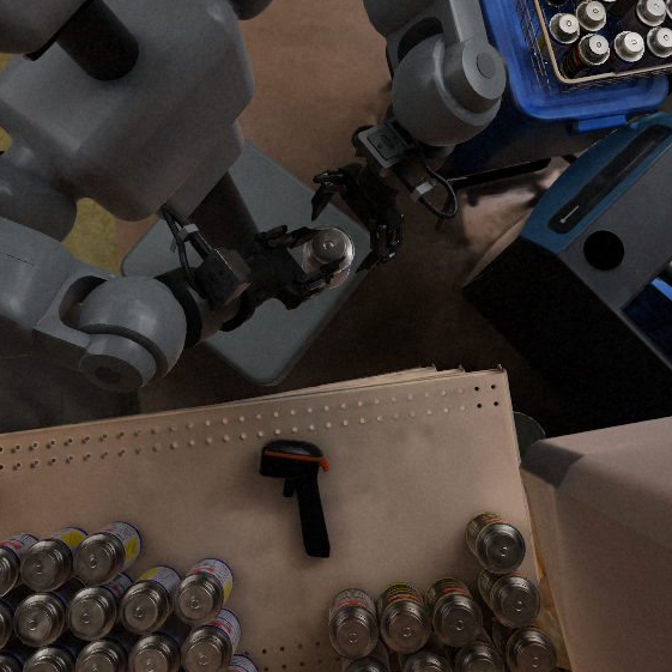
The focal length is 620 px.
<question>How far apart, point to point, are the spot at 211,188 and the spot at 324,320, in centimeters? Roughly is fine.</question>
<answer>82</answer>
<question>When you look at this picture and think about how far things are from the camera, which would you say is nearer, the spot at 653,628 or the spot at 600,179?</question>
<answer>spot at 653,628</answer>
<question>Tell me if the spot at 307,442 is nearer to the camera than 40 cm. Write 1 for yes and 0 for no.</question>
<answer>0</answer>
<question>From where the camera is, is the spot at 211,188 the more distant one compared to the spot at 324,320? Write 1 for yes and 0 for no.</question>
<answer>0</answer>
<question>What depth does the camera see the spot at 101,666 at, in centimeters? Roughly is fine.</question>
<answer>83</answer>
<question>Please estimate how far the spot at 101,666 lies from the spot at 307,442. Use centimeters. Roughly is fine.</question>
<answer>38</answer>
